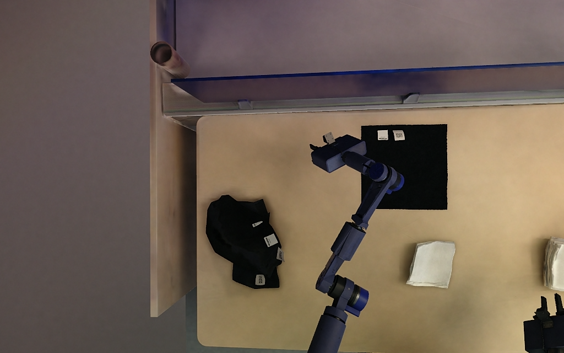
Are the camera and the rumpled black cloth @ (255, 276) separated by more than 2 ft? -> Yes.
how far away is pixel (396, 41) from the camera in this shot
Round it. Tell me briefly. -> The depth of pixel (396, 41) is 5 ft.
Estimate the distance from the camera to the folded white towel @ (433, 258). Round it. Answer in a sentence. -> Measured from the camera, the folded white towel @ (433, 258) is 4 ft away.
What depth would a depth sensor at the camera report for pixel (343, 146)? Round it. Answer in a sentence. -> By my estimate, pixel (343, 146) is 4 ft from the camera.
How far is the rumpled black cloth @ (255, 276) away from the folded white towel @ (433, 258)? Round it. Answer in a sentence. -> The actual distance between the rumpled black cloth @ (255, 276) and the folded white towel @ (433, 258) is close to 2 ft.
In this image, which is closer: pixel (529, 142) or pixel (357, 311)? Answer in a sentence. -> From the camera's viewpoint, the closer of pixel (529, 142) and pixel (357, 311) is pixel (357, 311).
